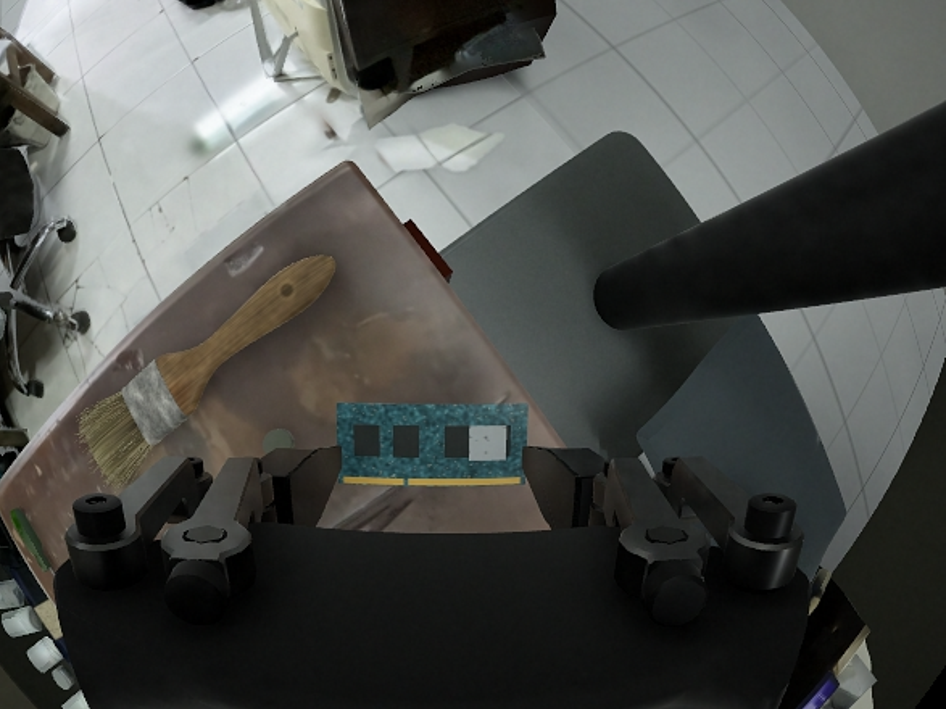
The gripper must shift which way to line up with the wooden handled brush at 136,427, left or right?

left

In the direction the gripper is pointing, how far off is the wooden handled brush at 136,427, in cm?

5.1 centimetres

